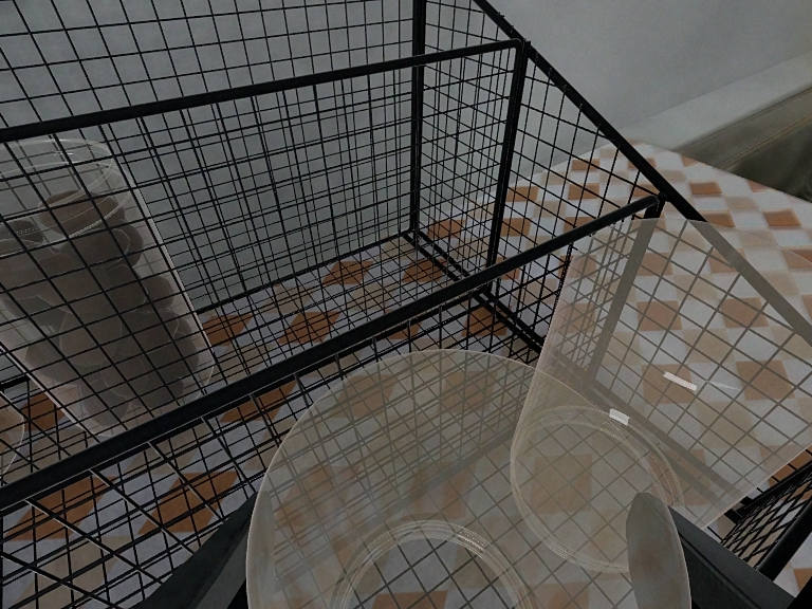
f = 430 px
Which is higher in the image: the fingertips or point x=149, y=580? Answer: The fingertips.
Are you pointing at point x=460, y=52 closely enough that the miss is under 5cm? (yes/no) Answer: No.
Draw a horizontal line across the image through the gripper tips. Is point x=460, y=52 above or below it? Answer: Above.
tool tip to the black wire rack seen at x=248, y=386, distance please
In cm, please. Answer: ~5.9cm.
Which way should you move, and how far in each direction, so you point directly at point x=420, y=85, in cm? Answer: 0.0cm left, then 9.7cm up.
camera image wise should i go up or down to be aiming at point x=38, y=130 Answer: Up.
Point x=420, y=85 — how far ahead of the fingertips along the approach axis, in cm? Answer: ~26.7cm.
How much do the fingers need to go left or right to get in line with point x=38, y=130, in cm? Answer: 12.1cm left.
